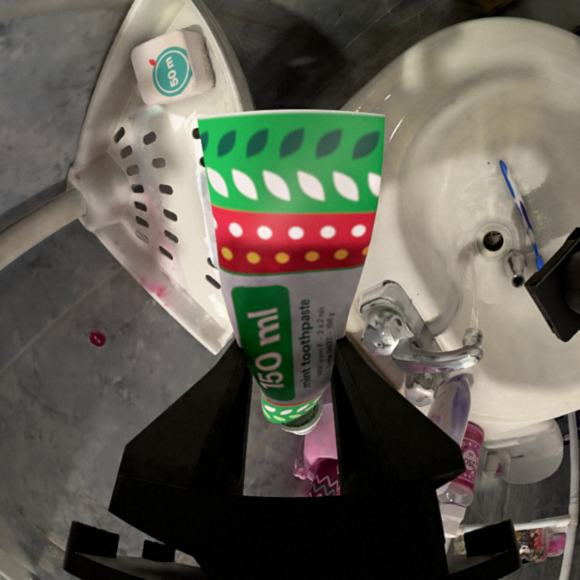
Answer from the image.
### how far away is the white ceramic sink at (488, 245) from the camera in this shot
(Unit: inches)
The estimated depth of the white ceramic sink at (488, 245) from the camera is 14.7 inches.

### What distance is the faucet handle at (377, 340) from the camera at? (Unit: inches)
The scene depth at the faucet handle at (377, 340) is 11.2 inches.

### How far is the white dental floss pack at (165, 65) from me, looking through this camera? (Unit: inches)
The white dental floss pack at (165, 65) is at a depth of 4.4 inches.

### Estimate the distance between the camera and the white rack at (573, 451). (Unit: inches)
Along the camera's viewing axis, the white rack at (573, 451) is 10.8 inches out.

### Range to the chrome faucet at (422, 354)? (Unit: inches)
The distance between the camera and the chrome faucet at (422, 354) comes out to 10.9 inches.

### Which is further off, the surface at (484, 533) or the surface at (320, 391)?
In this photo, of the surface at (484, 533) and the surface at (320, 391), the more distant one is the surface at (320, 391).

